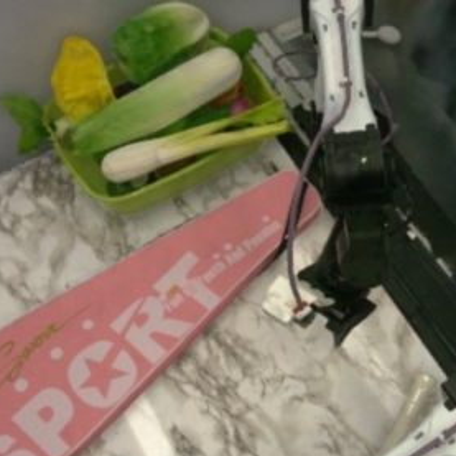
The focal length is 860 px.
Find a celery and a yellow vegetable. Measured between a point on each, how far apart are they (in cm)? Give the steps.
Celery: pixel (196, 142), depth ≈ 135.4 cm
Yellow vegetable: pixel (73, 65), depth ≈ 137.6 cm
Difference in the image plane ≈ 23.7 cm
Depth difference = 137.6 − 135.4 = 2.2 cm
Straight-line distance = √(difference in the image plane² + depth difference²) = √(23.7² + 2.2²) = 23.8 cm
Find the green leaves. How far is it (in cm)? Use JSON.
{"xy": [30, 122], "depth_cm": 141.3}
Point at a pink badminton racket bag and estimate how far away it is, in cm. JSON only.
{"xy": [30, 430], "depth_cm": 122.1}
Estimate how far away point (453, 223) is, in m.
1.387
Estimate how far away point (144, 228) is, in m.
1.413
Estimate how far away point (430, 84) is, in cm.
153.6
